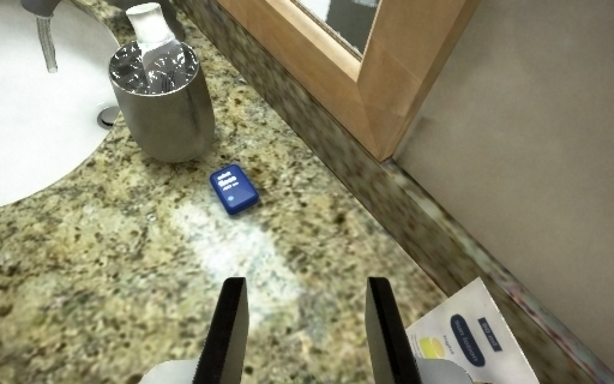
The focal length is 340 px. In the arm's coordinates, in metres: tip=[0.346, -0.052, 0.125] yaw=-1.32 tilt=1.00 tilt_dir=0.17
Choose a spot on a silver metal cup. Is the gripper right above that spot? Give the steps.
Silver metal cup: pixel (180, 124)
Where the gripper would land: (278, 353)
Offset right in the picture ≈ -0.104 m
Offset up in the picture ≈ 0.192 m
Picture right, in the arm's axes = (cos(yaw), sin(yaw)) = (cos(-1.32), sin(-1.32)) = (0.248, -0.969)
Picture up, in the arm's axes = (-sin(yaw), cos(yaw)) = (0.969, 0.248)
Move = offset right * picture right + offset up * picture up = -0.104 * (0.248, -0.969) + 0.192 * (0.969, 0.248) = (0.160, 0.148) m
Target = tip + move = (0.346, -0.052) + (0.160, 0.148) = (0.506, 0.096) m
Length of the move = sqrt(0.160^2 + 0.148^2) = 0.218 m
Lined up (within 0.02 m)? 0.218 >= 0.02, so no
